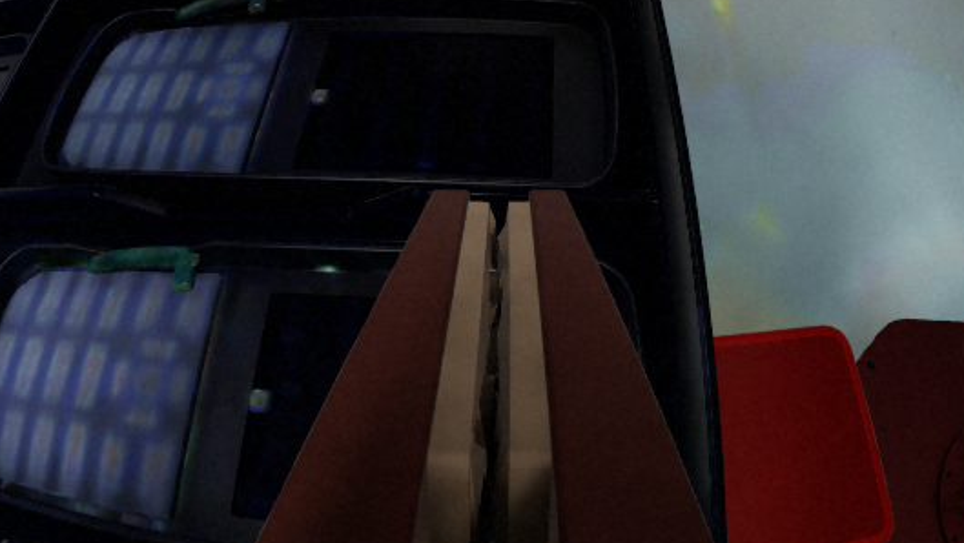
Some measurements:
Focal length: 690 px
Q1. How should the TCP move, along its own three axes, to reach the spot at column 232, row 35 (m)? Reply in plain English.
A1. 0.062m left, 0.022m up and 0.089m forward, relative to the hand.

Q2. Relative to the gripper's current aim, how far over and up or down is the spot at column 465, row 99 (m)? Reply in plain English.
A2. Shift it 0.008m left and 0.008m up.

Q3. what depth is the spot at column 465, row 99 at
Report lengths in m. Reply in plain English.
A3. 0.137m, roughly.

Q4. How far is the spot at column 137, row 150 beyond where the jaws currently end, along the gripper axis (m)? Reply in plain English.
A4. The spot at column 137, row 150 is 0.063m ahead.

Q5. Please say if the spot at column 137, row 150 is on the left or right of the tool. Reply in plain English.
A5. The spot at column 137, row 150? left.

